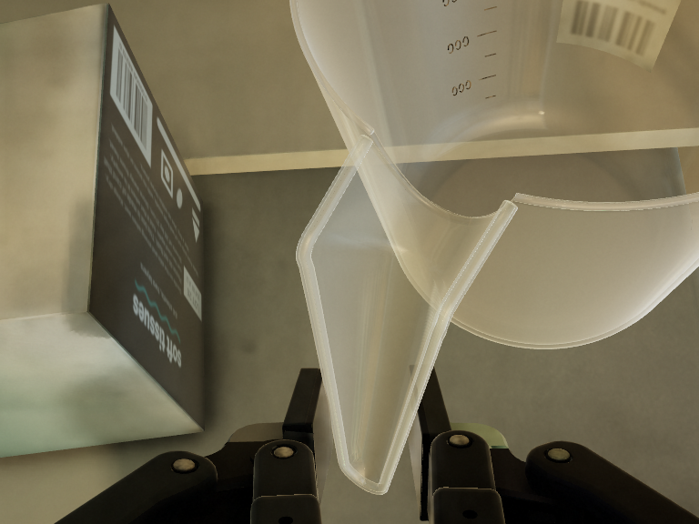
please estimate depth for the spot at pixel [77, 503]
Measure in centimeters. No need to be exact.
31

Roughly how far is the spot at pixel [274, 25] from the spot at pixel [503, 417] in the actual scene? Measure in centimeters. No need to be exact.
21

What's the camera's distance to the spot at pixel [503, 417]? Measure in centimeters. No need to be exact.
30

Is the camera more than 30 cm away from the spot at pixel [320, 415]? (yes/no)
no

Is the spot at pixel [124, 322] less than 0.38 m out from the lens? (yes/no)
yes

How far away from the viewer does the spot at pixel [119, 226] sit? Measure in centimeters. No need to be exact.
24

